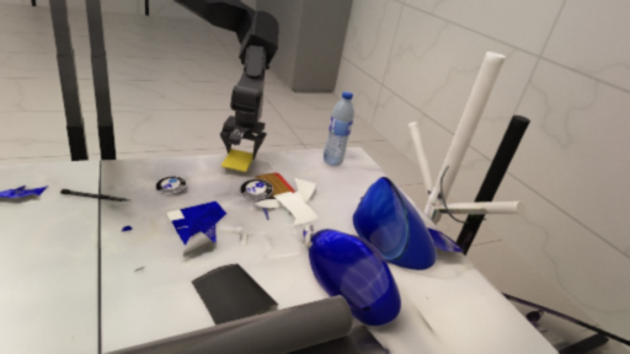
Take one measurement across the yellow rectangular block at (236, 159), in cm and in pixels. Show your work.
True size ≈ 7.2 cm
Edges: (225, 157), (250, 163)
Apparent size = √((250 − 225)² + (163 − 157)²) = 26 px
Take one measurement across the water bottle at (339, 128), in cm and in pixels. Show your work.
True size ≈ 20.1 cm
Edges: (331, 165), (346, 99)
Apparent size = √((346 − 331)² + (165 − 99)²) = 68 px
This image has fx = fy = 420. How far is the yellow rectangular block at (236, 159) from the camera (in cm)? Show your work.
Distance from the camera = focal length × true size ÷ apparent size = 420 × 7.2 ÷ 26 = 116.3 cm
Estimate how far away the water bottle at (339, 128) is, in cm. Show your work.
Distance from the camera = focal length × true size ÷ apparent size = 420 × 20.1 ÷ 68 = 124.1 cm
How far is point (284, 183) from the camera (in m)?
1.105
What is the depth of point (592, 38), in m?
1.818
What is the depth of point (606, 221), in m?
1.827
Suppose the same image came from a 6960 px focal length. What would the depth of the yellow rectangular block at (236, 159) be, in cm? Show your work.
Distance from the camera = focal length × true size ÷ apparent size = 6960 × 7.2 ÷ 26 = 1927.4 cm
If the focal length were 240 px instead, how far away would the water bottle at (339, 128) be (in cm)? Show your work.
Distance from the camera = focal length × true size ÷ apparent size = 240 × 20.1 ÷ 68 = 70.9 cm
